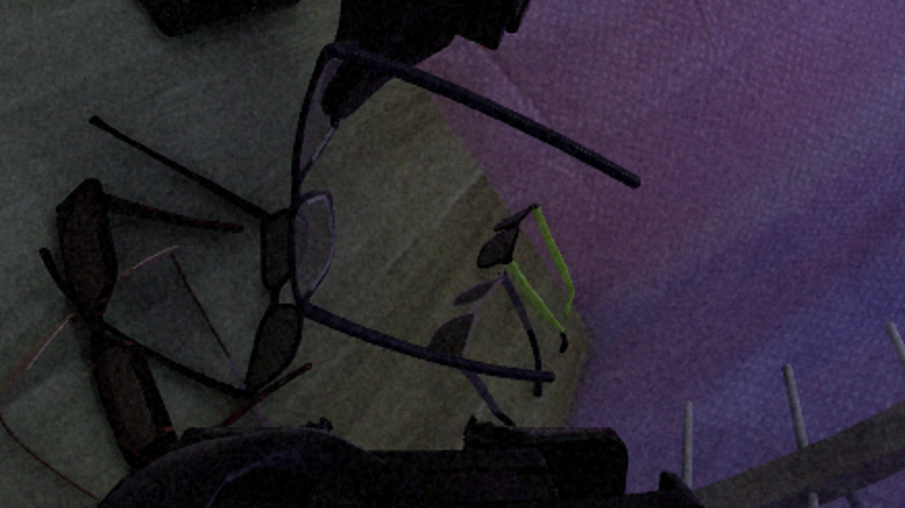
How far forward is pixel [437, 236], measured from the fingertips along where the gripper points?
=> 437 mm
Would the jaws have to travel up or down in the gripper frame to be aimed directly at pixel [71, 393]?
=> down
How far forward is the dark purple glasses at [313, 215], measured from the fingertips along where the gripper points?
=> 119 mm
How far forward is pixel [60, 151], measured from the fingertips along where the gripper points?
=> 168 mm
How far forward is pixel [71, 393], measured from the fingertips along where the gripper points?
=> 97 mm
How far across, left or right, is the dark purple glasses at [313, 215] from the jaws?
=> left: 40 mm
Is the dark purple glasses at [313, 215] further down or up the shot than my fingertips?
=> up
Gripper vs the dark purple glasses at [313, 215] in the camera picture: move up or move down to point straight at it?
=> up
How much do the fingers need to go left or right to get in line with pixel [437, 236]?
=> right: 35 mm
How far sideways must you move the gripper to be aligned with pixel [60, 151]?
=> left: 195 mm
